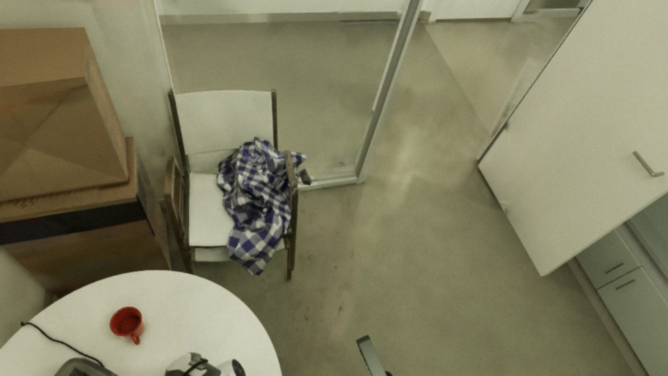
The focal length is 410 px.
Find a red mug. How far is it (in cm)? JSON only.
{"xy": [126, 325], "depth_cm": 135.3}
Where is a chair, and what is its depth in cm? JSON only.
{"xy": [241, 117], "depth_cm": 187.3}
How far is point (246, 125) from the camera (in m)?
1.90
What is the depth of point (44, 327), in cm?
131.6
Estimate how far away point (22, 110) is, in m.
1.22
